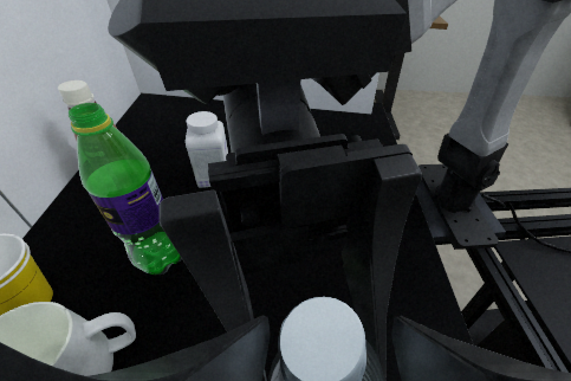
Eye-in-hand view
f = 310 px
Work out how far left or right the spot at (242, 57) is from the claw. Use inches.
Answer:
1.3 in left
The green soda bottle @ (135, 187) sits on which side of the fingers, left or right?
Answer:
left
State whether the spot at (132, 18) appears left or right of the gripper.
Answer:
left
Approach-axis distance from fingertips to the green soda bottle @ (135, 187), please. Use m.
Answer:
0.197 m
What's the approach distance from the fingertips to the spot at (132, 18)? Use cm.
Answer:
7.7 cm
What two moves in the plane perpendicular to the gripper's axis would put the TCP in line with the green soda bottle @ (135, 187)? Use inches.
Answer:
7.8 in left and 1.8 in down
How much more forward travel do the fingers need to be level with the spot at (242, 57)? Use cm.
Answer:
3.7 cm
